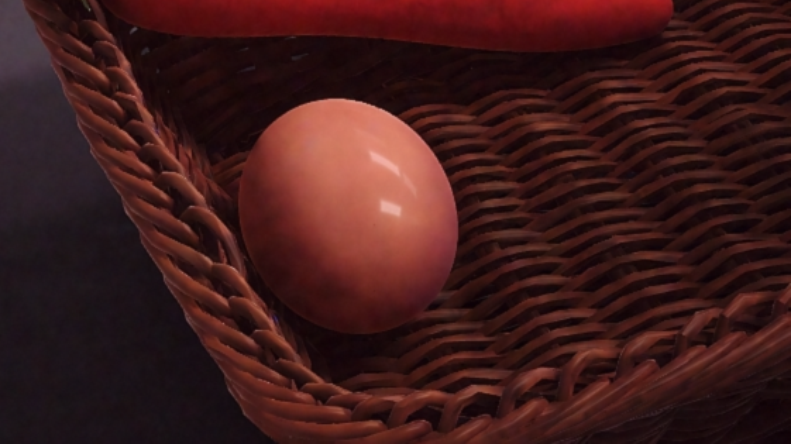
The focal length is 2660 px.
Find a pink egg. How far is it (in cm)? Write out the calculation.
Pixel: (353, 169)
Opposite edges: (263, 132), (432, 301)
Size in the image = √((432 - 263)² + (301 - 132)²) = 239 px
Physical size ≈ 5.0 cm
Depth = focal length · physical size / size in the image = 2660 · 5.0 / 239 = 55.6 cm
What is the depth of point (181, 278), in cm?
48.7
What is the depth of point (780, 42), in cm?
61.6
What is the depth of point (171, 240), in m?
0.495
